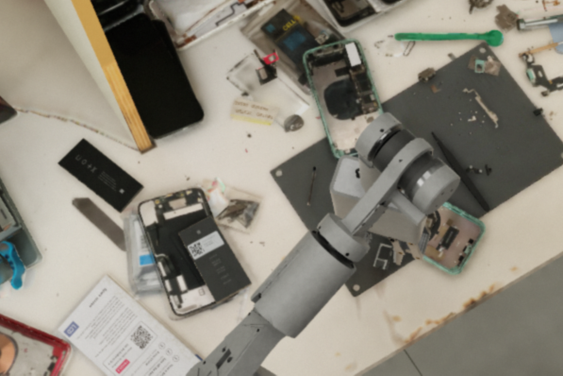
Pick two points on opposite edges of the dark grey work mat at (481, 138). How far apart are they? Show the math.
Real span ≈ 18.4 cm
Edges: (434, 72), (519, 191)
Apparent span = √((519 - 434)² + (191 - 72)²) = 146 px
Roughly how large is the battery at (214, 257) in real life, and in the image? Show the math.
Real span ≈ 9.9 cm
Edges: (195, 223), (234, 294)
Apparent span = √((234 - 195)² + (294 - 223)²) = 81 px
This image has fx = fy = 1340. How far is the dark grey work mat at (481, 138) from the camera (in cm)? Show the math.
Depth = focal length × real span / apparent span = 1340 × 18.4 / 146 = 168.9 cm
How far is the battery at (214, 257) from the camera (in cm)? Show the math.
Depth = focal length × real span / apparent span = 1340 × 9.9 / 81 = 163.8 cm
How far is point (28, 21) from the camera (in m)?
1.713
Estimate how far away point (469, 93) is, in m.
1.646
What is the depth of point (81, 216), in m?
1.608
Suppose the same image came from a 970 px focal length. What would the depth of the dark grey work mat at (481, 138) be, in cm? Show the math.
Depth = focal length × real span / apparent span = 970 × 18.4 / 146 = 122.2 cm
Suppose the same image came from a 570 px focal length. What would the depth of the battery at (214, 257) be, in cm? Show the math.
Depth = focal length × real span / apparent span = 570 × 9.9 / 81 = 69.7 cm
